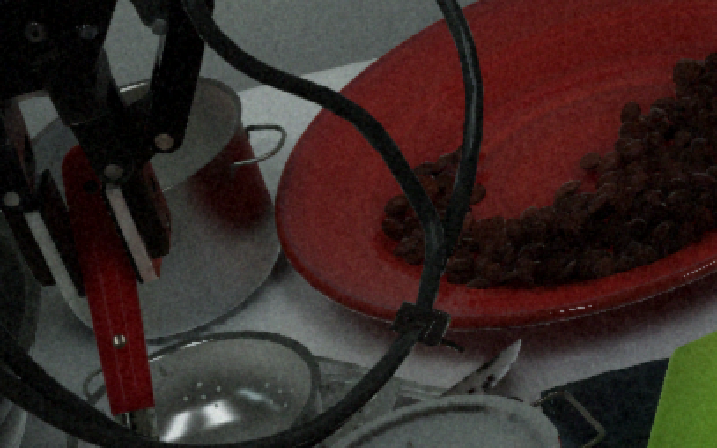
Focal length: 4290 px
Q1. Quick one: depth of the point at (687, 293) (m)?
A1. 1.59 m

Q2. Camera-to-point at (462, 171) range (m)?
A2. 1.19 m

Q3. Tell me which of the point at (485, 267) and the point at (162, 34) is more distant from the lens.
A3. the point at (485, 267)

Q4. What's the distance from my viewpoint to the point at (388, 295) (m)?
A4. 1.61 m

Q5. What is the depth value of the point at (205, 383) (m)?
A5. 1.60 m

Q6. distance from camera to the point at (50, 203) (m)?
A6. 1.31 m

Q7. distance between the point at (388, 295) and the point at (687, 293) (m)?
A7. 0.11 m

